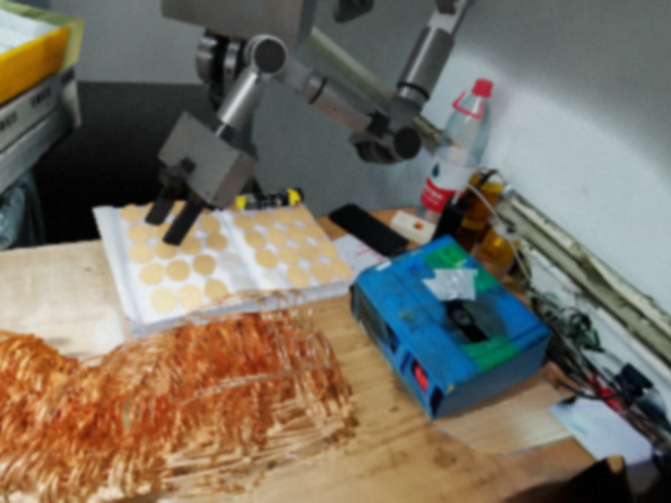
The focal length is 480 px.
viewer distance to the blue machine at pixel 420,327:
70.2 centimetres.
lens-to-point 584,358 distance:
85.1 centimetres.
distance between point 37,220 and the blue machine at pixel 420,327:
77.5 centimetres.
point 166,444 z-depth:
54.6 centimetres.
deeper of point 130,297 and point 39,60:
Point 39,60.
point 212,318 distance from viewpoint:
69.6 centimetres.
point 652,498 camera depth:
67.4 centimetres.
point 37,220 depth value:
93.8 centimetres.
